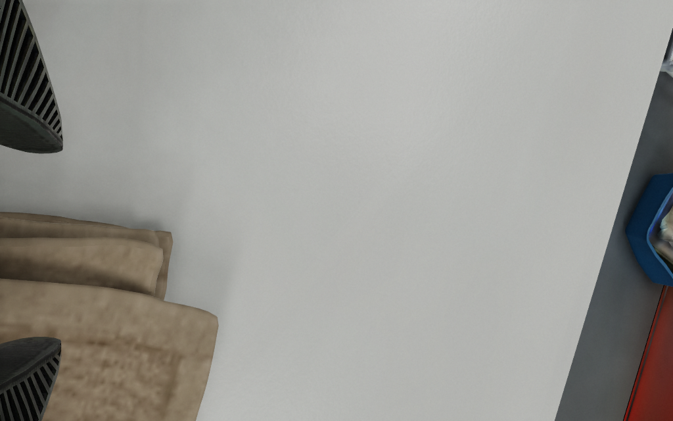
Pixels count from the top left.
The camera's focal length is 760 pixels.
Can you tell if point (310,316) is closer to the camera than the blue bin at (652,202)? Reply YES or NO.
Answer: YES
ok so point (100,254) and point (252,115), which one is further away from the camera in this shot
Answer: point (252,115)
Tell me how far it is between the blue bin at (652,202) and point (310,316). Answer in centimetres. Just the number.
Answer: 171.2
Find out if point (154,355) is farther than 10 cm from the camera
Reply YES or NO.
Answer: YES
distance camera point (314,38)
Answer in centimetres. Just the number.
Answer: 34.3
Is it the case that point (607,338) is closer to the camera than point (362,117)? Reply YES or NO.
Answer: NO
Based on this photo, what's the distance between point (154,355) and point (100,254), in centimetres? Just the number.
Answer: 4.2
